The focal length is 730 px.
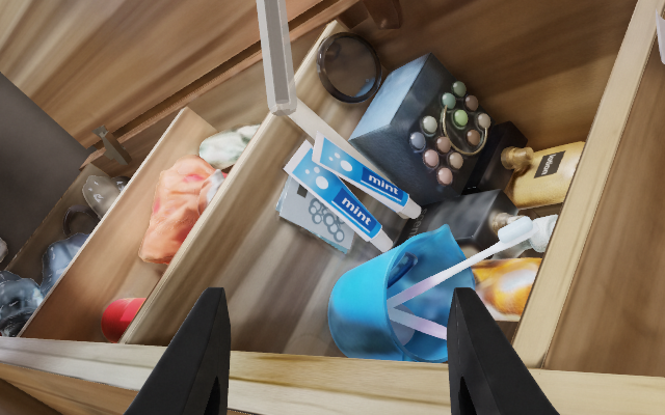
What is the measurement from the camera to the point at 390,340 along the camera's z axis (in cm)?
58.6

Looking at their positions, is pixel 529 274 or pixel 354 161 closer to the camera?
pixel 529 274

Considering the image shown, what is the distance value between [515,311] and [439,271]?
80 millimetres

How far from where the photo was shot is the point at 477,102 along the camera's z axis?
71.0 cm

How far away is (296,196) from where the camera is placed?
0.655m

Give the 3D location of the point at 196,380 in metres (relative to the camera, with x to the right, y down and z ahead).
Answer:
(-0.019, 0.025, 0.103)

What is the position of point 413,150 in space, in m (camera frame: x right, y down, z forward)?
(0.074, -0.052, 0.666)

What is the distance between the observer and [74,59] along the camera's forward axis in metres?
1.096

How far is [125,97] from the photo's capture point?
1103 millimetres

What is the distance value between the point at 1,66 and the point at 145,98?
1.229ft

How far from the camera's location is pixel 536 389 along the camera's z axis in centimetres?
10.0

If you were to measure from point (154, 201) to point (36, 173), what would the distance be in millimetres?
563

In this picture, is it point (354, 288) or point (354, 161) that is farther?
point (354, 161)

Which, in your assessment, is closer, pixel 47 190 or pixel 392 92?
pixel 392 92

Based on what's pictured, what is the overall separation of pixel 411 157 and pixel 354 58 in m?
0.118

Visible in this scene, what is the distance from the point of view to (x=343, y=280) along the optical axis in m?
0.655

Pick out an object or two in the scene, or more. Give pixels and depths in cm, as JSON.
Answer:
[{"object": "grey card", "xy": [322, 224], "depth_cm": 66.8}, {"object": "blue toothpaste tube", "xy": [354, 170], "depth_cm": 67.6}, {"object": "blue-grey box", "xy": [414, 136], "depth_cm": 65.8}, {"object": "round black mirror", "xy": [343, 51], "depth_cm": 70.5}]

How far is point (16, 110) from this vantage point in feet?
4.502
